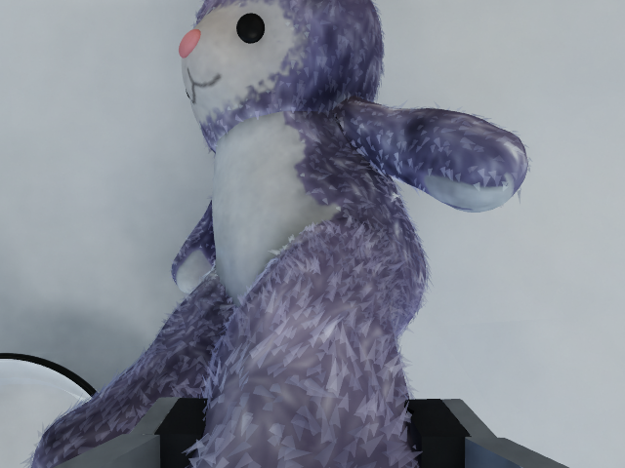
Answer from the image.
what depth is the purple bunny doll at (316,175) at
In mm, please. 145
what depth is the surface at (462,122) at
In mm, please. 128
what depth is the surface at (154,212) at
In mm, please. 278
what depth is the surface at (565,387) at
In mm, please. 293
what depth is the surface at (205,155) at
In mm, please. 281
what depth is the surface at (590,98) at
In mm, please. 300
